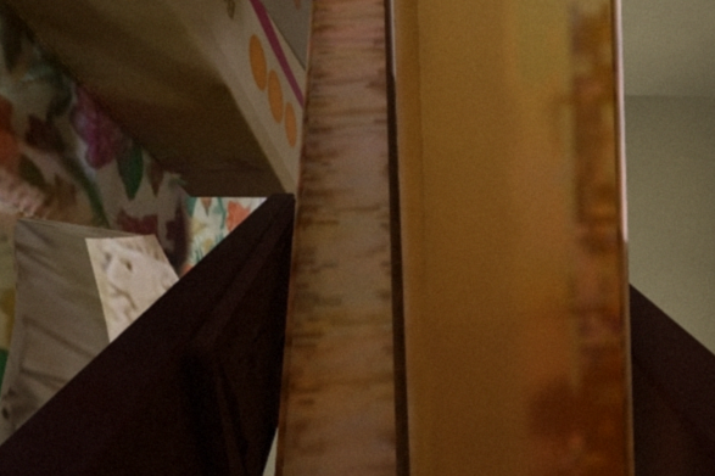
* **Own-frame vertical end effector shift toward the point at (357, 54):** Up.
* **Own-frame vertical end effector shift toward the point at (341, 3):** Up.
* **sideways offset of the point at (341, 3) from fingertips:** Left by 1 cm.
